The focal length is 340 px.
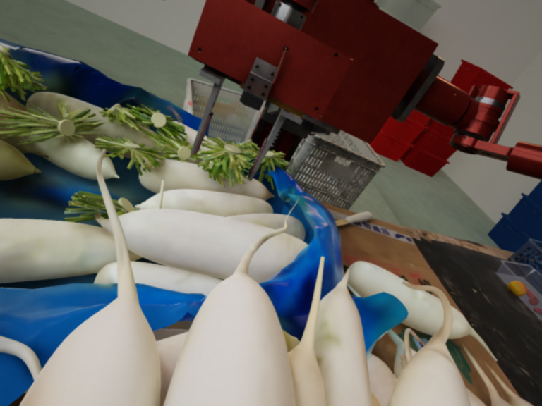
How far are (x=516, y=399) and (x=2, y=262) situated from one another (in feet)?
2.17

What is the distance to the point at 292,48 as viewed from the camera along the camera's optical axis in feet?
1.19

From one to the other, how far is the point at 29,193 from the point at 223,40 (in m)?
0.31

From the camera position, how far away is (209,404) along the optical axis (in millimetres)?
144

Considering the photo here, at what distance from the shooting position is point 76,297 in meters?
0.29

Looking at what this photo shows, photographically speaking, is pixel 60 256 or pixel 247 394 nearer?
pixel 247 394

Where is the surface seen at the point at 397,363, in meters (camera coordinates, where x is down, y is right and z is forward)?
(0.196, 0.154, 0.416)

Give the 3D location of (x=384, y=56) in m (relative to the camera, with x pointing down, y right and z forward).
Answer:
(-0.283, 0.219, 0.657)

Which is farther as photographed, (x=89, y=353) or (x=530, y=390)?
(x=530, y=390)

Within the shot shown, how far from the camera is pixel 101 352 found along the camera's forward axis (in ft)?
0.51

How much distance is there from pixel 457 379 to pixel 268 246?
21.4 centimetres

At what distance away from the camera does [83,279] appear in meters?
0.35

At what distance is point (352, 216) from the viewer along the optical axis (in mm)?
768

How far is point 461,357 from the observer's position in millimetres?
565

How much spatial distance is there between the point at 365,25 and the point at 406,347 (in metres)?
0.55

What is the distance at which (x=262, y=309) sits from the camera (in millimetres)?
201

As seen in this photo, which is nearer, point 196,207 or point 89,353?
point 89,353
